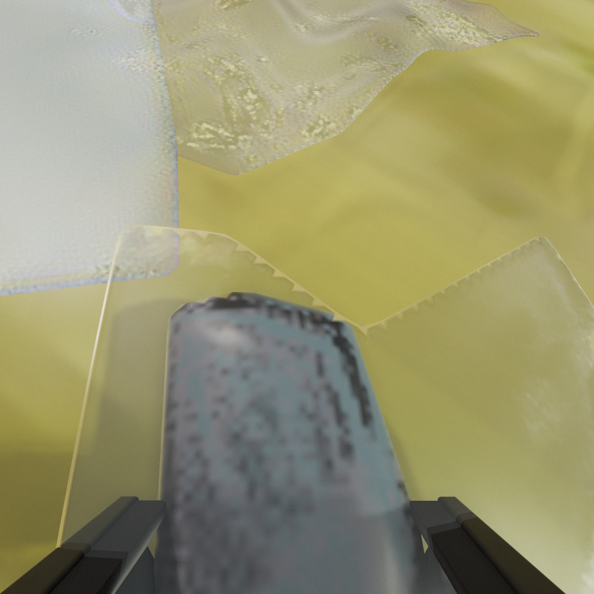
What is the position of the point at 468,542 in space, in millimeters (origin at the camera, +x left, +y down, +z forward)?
(-34, 49, 73)

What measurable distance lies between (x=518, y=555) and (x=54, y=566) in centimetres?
8.3

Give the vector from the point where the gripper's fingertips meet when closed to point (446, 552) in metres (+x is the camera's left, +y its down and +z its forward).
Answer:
(-0.031, -0.013, -0.027)

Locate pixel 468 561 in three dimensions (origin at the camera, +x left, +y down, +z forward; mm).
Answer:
(-32, 49, 67)

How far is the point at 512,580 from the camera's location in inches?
2.41

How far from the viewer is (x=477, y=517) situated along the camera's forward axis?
0.267ft

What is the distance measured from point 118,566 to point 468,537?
0.068 metres

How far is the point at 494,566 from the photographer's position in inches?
2.59

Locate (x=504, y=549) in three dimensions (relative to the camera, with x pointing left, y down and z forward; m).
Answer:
(-0.039, 0.048, 0.070)

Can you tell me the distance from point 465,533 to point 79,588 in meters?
0.073

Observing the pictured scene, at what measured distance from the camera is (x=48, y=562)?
0.066 m

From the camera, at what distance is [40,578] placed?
61 millimetres

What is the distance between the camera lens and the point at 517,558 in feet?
0.220

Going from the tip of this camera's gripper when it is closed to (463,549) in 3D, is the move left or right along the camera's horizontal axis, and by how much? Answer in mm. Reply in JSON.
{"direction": "right", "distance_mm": 35}

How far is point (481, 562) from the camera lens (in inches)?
2.65

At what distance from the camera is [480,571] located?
64 millimetres

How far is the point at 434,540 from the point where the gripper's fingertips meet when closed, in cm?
4.0

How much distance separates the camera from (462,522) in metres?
0.080
